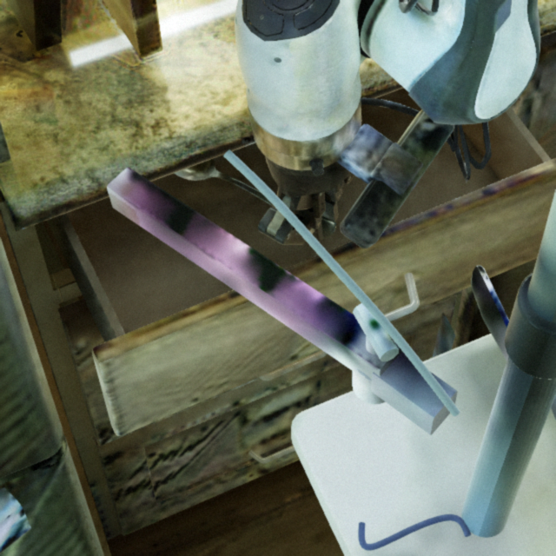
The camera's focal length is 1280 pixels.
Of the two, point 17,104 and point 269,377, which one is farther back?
point 269,377

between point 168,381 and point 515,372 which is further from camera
point 168,381

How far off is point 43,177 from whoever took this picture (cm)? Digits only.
107

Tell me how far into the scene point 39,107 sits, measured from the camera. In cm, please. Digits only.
111

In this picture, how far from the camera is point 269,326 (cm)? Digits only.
112

